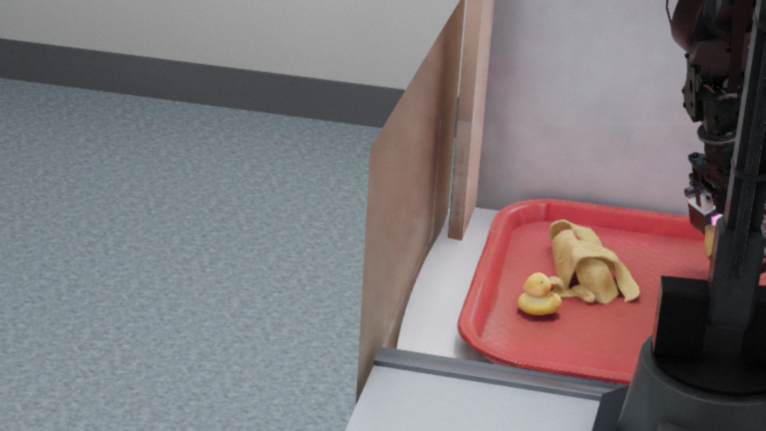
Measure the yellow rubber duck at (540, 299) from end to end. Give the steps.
Actual span ≈ 3.2 cm
Edge pixels: (524, 283), (553, 312)
Span in the image = sqrt((553 - 524)^2 + (312 - 283)^2) = 41 px
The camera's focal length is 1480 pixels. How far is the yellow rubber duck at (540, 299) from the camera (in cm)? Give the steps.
Distance = focal length * actual span / span in the image = 1480 * 3.2 / 41 = 115.5 cm
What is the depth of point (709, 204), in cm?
119.4
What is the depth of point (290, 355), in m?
2.546
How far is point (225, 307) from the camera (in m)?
2.688
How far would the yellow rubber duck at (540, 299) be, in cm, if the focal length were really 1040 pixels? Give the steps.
Distance = focal length * actual span / span in the image = 1040 * 3.2 / 41 = 81.2 cm
